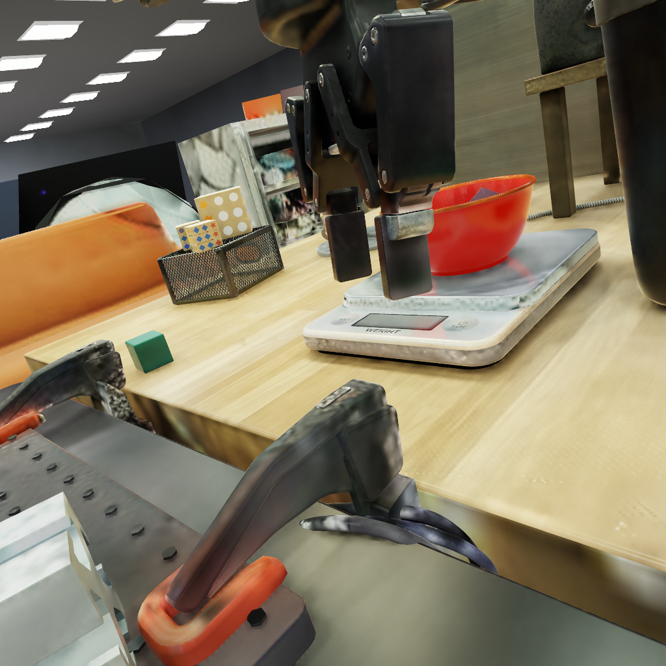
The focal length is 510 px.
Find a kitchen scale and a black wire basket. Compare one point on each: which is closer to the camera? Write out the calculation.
Kitchen scale: at (533, 284), depth ≈ 30.8 cm
Black wire basket: at (185, 281), depth ≈ 61.1 cm
Depths: 30.8 < 61.1
Closer: kitchen scale
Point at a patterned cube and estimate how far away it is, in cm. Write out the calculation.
Pixel: (205, 231)
Opposite edges: (199, 222), (208, 250)
Size in pixels = √((208 - 199)² + (250 - 222)²) = 29 px
Physical size ≈ 3.4 cm
Depth = focal length · physical size / size in pixels = 510 · 3.4 / 29 = 59.8 cm
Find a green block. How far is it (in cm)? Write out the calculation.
Pixel: (152, 348)
Opposite edges: (132, 358), (167, 344)
Size in pixels = √((167 - 132)² + (358 - 344)²) = 38 px
Physical size ≈ 3.3 cm
Depth = focal length · physical size / size in pixels = 510 · 3.3 / 38 = 44.3 cm
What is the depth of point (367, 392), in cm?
19.2
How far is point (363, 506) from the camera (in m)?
0.194
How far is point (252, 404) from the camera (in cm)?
31.2
